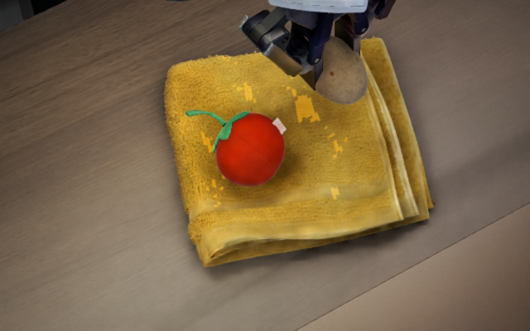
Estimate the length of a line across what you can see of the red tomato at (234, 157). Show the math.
True size ≈ 5.0 cm
Edge pixels: (234, 183), (236, 115)
Size in pixels = √((236 - 234)² + (183 - 115)²) = 68 px
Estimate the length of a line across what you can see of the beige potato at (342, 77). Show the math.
True size ≈ 4.2 cm
Edge pixels: (337, 103), (350, 47)
Size in pixels = √((350 - 337)² + (103 - 47)²) = 57 px
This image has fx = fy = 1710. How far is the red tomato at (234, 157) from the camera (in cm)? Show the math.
Depth = focal length × true size / size in pixels = 1710 × 5.0 / 68 = 125.7 cm
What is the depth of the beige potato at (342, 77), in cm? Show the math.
Depth = focal length × true size / size in pixels = 1710 × 4.2 / 57 = 126.0 cm
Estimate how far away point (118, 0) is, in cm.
137.3
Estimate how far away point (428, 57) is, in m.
1.343
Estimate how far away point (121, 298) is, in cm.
123.4
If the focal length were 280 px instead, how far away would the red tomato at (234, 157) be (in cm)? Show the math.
Depth = focal length × true size / size in pixels = 280 × 5.0 / 68 = 20.6 cm
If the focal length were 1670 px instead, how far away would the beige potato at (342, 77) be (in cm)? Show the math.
Depth = focal length × true size / size in pixels = 1670 × 4.2 / 57 = 123.1 cm
